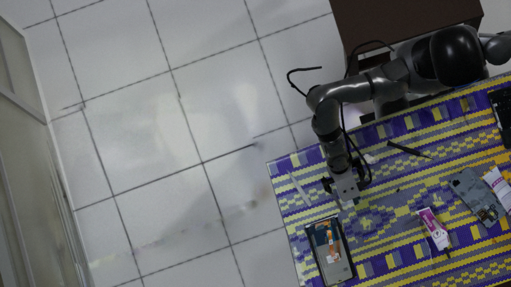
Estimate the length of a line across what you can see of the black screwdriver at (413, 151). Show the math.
Real size ≈ 13.0 cm
Endpoints: (387, 142), (433, 159)
Size in pixels = √((433 − 387)² + (159 − 142)²) = 49 px
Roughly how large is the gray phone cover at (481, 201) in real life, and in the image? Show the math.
Real size ≈ 16.1 cm
Endpoints: (457, 174), (498, 220)
Size in pixels = √((498 − 457)² + (220 − 174)²) = 62 px
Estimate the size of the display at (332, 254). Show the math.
Real size ≈ 16.5 cm
Endpoints: (322, 222), (341, 281)
Size in pixels = √((341 − 322)² + (281 − 222)²) = 62 px
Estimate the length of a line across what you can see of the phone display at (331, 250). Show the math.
Real size ≈ 9.4 cm
Endpoints: (313, 256), (347, 245)
Size in pixels = √((347 − 313)² + (256 − 245)²) = 36 px
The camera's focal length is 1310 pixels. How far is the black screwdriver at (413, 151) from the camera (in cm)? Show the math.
Distance = focal length × real size ÷ size in pixels = 1310 × 13.0 ÷ 49 = 347.6 cm
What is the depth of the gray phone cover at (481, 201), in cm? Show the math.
Distance = focal length × real size ÷ size in pixels = 1310 × 16.1 ÷ 62 = 340.2 cm
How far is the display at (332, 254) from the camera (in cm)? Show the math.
Distance = focal length × real size ÷ size in pixels = 1310 × 16.5 ÷ 62 = 348.6 cm
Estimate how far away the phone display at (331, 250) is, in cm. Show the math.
Distance = focal length × real size ÷ size in pixels = 1310 × 9.4 ÷ 36 = 342.1 cm
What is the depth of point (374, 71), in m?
3.166
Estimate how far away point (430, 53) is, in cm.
313.5
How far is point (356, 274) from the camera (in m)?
3.420
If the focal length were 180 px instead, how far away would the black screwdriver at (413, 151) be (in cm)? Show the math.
Distance = focal length × real size ÷ size in pixels = 180 × 13.0 ÷ 49 = 47.8 cm
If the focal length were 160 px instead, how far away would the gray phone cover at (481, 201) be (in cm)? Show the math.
Distance = focal length × real size ÷ size in pixels = 160 × 16.1 ÷ 62 = 41.5 cm
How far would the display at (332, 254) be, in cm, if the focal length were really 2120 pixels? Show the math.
Distance = focal length × real size ÷ size in pixels = 2120 × 16.5 ÷ 62 = 564.2 cm
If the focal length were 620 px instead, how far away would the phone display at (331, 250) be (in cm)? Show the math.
Distance = focal length × real size ÷ size in pixels = 620 × 9.4 ÷ 36 = 161.9 cm
